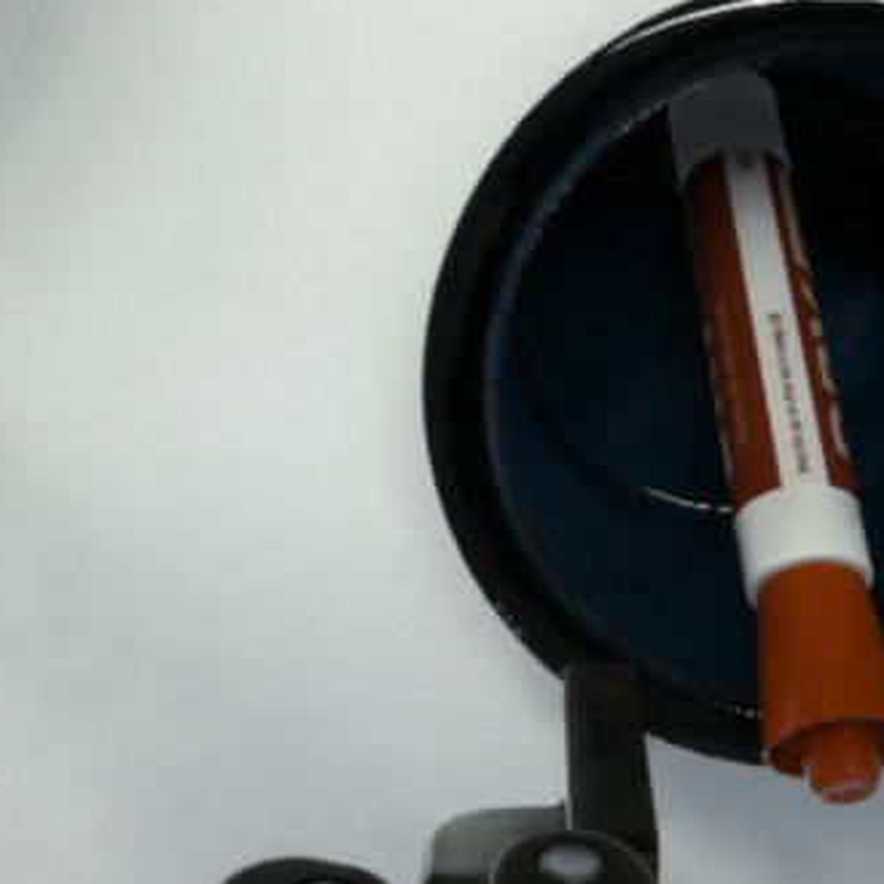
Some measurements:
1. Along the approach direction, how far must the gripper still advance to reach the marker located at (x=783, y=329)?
Close to 7 centimetres.
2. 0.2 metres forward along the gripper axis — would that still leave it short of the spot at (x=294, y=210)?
No.
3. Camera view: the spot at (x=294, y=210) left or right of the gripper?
My answer: left.
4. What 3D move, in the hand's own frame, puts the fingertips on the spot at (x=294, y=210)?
You'd move 7 centimetres left, 4 centimetres up and 14 centimetres forward.
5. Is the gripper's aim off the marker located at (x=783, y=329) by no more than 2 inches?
Yes.
